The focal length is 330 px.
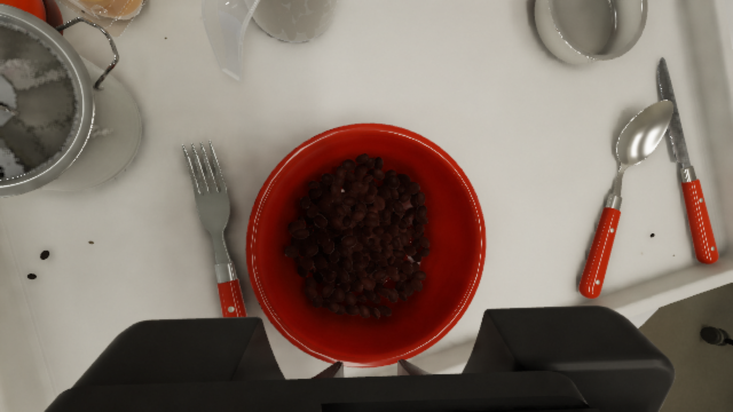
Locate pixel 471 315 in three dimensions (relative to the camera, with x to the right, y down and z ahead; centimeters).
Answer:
(9.3, 9.8, 29.4)

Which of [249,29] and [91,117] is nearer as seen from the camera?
[91,117]

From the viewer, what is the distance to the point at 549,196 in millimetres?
308

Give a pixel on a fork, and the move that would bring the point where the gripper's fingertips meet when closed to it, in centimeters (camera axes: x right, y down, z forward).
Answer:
(227, 280), offset (-10.6, -1.7, 9.8)

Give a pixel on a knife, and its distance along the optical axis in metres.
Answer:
[703,248], 0.329 metres

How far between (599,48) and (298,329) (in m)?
0.365

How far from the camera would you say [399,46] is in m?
0.279

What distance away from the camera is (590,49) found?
1.022 feet

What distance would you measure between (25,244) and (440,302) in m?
0.296

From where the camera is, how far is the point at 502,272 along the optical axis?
30.0 cm

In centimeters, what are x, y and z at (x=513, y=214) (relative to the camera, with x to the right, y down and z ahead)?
(13.4, 0.8, 30.1)

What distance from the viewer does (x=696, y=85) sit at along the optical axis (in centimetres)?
33.5

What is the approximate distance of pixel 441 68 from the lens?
0.286m

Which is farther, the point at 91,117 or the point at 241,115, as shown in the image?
the point at 241,115

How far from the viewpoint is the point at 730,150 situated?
0.324 meters

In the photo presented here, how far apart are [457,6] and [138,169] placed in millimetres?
292

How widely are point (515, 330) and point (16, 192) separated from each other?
0.784 ft

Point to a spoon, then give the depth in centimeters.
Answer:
(646, 140), 31.8 centimeters

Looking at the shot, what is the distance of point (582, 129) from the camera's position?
314 millimetres
